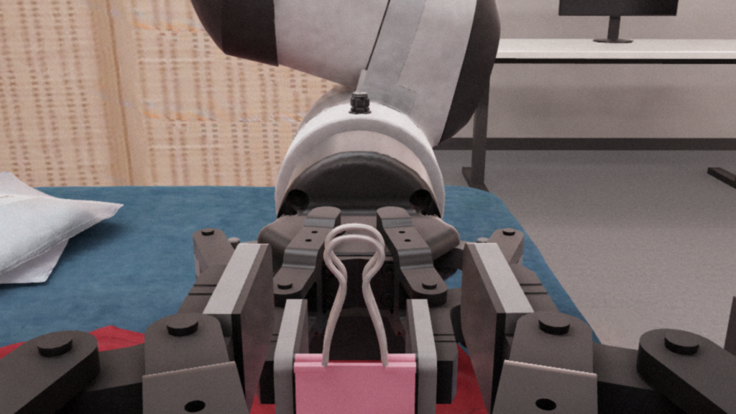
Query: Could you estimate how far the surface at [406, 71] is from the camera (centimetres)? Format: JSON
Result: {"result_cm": 39.1}
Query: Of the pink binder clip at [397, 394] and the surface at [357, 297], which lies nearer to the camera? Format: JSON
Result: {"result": "pink binder clip at [397, 394]"}
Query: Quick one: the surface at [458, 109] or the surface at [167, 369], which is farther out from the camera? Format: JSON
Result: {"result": "surface at [458, 109]"}
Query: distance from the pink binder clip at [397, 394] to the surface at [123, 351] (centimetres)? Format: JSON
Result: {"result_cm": 8.9}
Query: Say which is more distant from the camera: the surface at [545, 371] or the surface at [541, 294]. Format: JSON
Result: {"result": "surface at [541, 294]"}
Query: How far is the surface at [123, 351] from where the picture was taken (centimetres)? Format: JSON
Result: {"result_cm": 11.5}
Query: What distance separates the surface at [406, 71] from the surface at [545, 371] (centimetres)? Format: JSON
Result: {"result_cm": 31.6}
